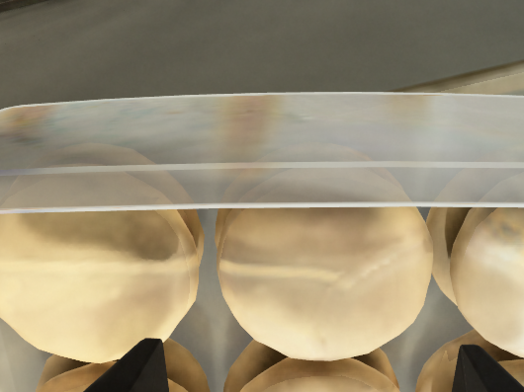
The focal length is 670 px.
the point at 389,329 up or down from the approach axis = down
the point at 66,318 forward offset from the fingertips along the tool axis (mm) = 20
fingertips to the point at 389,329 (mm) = 28
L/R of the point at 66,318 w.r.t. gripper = left
